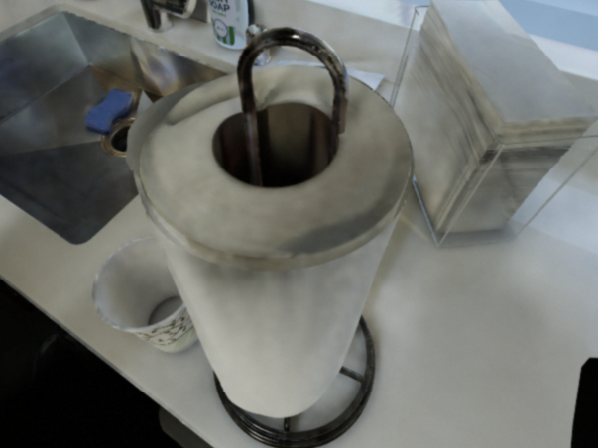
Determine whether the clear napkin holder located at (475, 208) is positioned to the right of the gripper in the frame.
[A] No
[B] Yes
B
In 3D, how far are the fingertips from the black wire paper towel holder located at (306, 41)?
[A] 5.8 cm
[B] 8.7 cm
B
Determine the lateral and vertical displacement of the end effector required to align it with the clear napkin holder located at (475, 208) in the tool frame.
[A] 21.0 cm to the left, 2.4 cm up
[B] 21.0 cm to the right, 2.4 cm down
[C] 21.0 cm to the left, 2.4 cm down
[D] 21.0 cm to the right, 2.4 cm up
B
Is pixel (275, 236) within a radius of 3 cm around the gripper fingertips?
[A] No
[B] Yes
A
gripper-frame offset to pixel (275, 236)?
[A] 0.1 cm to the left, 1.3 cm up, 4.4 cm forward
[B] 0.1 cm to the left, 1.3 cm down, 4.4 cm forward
A
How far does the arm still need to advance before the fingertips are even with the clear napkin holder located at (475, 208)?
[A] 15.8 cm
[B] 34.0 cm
B
